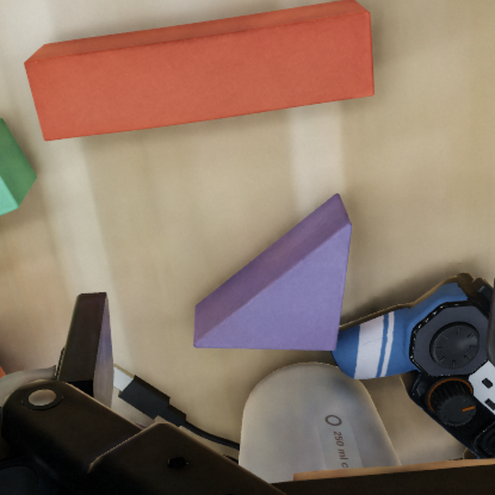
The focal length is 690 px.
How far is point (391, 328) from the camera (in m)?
0.36
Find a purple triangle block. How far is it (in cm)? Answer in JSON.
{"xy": [273, 308], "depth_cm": 34.7}
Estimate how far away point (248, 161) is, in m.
0.36
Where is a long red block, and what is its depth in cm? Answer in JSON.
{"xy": [294, 73], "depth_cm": 29.8}
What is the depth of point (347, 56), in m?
0.29
